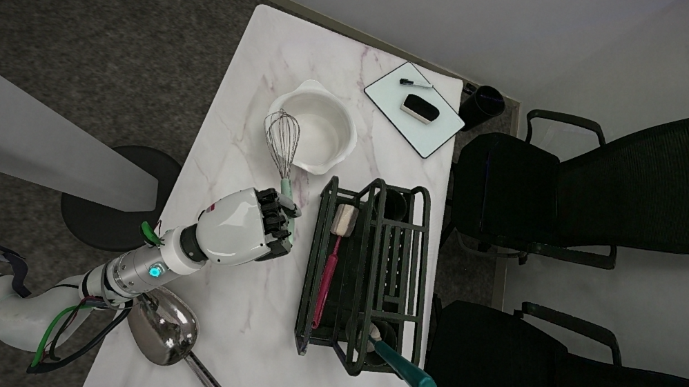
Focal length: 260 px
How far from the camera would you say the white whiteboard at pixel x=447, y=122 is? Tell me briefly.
Estimated at 85.9 cm.

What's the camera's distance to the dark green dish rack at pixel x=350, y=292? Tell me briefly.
About 64.7 cm from the camera.

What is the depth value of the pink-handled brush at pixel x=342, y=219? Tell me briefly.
About 57.1 cm.

